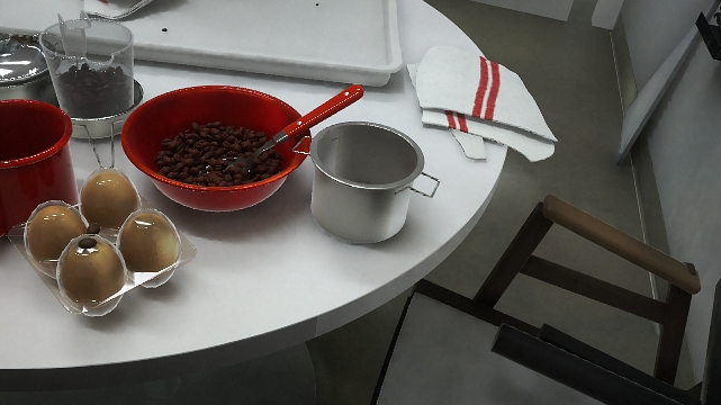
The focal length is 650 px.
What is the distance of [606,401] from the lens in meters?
0.75

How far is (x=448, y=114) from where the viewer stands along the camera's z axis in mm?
745

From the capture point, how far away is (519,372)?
0.89 metres

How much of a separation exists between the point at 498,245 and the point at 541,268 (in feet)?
2.62

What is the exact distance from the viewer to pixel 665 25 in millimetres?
2107

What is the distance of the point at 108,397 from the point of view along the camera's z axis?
3.923 ft

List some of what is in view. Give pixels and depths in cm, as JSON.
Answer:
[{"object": "red striped cloth", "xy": [474, 89], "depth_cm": 78.1}, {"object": "red mug", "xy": [27, 162], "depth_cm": 48.1}, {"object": "metal cooking pot", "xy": [367, 209], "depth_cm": 54.3}, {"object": "chair", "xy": [435, 394], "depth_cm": 84.5}]

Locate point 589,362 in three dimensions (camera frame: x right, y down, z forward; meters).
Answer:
(0.271, 0.189, 0.762)

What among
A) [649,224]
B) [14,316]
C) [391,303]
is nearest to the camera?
[14,316]

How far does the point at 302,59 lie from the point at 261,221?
251 millimetres

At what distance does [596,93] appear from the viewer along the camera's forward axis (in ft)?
7.86

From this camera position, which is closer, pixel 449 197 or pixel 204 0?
pixel 449 197

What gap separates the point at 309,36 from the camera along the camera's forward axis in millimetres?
857

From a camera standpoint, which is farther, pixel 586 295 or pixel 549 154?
pixel 586 295

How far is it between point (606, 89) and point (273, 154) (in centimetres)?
211.1

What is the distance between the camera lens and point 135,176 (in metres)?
0.60

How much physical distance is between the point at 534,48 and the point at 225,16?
200.4cm

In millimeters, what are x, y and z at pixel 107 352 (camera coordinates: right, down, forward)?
(-177, 105, 455)
